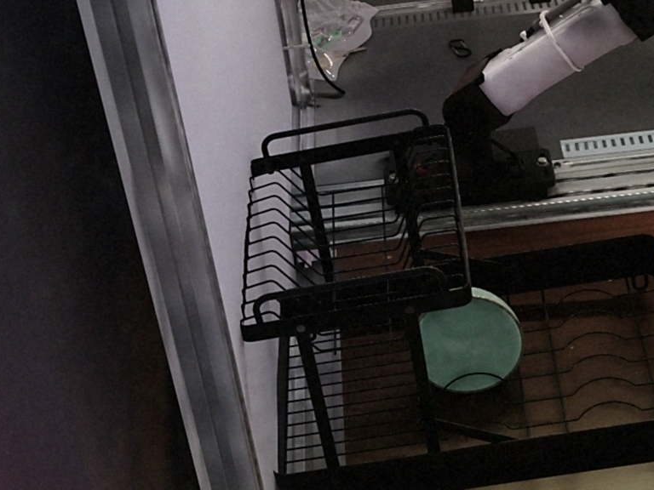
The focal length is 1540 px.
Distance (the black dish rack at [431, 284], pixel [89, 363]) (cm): 66
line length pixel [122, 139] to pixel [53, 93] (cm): 16
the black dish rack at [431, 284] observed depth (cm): 164
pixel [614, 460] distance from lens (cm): 141
